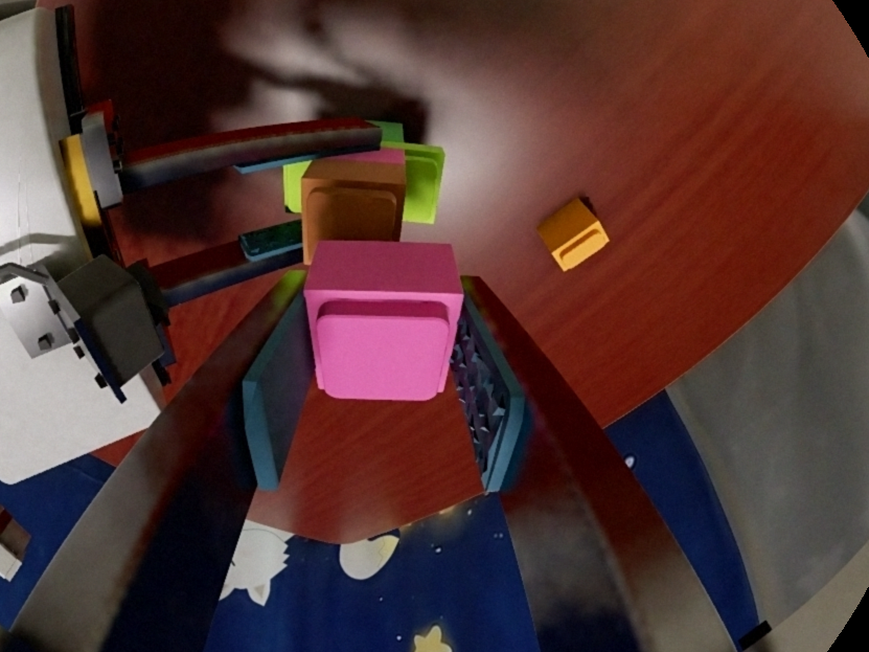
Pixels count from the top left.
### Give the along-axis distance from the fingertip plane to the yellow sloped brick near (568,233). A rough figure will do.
Around 4 in

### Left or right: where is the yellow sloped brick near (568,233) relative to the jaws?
Right

